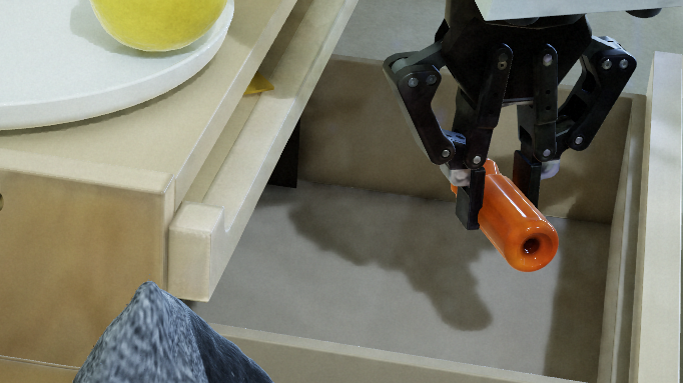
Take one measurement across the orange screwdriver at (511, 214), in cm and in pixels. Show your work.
Physical size ~ 3.1 cm
Edge pixels: (487, 237), (529, 200)
Size in the image = sqrt((529 - 487)**2 + (237 - 200)**2) = 56 px
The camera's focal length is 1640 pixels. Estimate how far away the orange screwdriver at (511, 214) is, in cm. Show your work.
Depth = focal length * physical size / size in the image = 1640 * 3.1 / 56 = 90.8 cm
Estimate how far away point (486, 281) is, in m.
1.00
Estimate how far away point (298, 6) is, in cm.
100.5
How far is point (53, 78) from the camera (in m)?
0.80
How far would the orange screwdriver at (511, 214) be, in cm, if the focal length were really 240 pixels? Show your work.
Depth = focal length * physical size / size in the image = 240 * 3.1 / 56 = 13.3 cm
